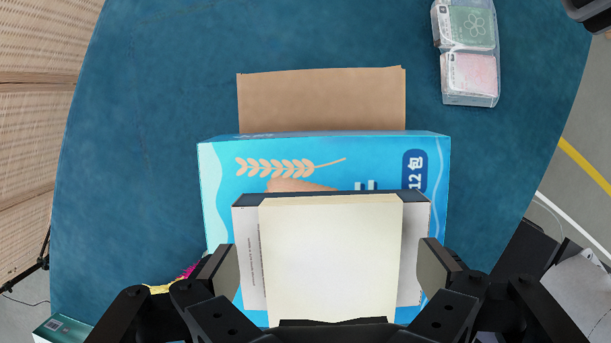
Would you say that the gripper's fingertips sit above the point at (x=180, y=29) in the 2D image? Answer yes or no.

No

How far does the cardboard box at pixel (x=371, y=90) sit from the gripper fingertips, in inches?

5.5in

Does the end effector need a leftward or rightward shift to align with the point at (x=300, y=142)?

Left

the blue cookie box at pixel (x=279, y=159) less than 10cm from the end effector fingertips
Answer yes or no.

Yes

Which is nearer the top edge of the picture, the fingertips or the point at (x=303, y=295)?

The fingertips

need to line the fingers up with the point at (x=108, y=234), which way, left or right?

Left

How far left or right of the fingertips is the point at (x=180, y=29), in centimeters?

Left: 18.5cm

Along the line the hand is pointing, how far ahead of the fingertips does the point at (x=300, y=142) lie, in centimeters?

5.3cm

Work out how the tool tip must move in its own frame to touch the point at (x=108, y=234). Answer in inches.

Left: 13.1in, down: 4.1in, forward: 10.4in

